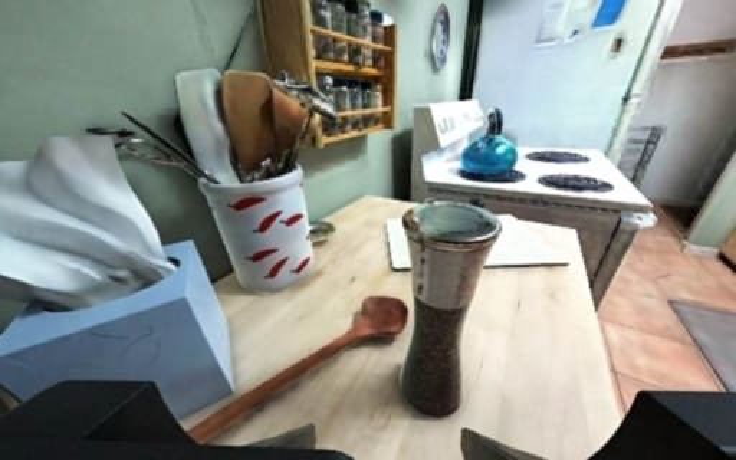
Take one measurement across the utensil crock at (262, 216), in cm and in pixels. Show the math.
Actual size ≈ 12.6 cm
Endpoints: (221, 234), (304, 199)
Apparent size = √((304 − 221)² + (234 − 199)²) = 90 px
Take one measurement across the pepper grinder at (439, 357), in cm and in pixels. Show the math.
Actual size ≈ 4.8 cm
Endpoints: (407, 352), (462, 361)
Apparent size = √((462 − 407)² + (361 − 352)²) = 56 px
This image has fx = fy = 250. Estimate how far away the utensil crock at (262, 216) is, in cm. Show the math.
Depth = focal length × actual size / apparent size = 250 × 12.6 / 90 = 35.0 cm
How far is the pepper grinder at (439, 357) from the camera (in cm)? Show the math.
Depth = focal length × actual size / apparent size = 250 × 4.8 / 56 = 21.4 cm
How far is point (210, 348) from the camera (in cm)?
22.4
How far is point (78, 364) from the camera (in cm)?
17.7
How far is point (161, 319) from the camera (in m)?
0.19
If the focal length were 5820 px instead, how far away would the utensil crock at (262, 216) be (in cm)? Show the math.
Depth = focal length × actual size / apparent size = 5820 × 12.6 / 90 = 814.8 cm
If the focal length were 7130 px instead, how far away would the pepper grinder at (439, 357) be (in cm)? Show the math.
Depth = focal length × actual size / apparent size = 7130 × 4.8 / 56 = 611.1 cm
